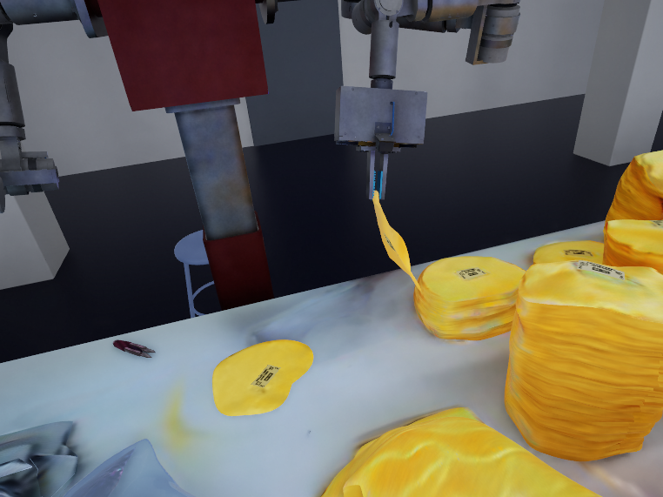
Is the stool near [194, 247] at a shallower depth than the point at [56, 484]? no
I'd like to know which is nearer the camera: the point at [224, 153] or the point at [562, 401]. the point at [562, 401]
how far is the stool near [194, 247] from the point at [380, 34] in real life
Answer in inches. 53.4 inches
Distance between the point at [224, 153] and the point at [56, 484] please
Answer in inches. 25.0 inches
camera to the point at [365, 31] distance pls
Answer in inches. 29.2 inches
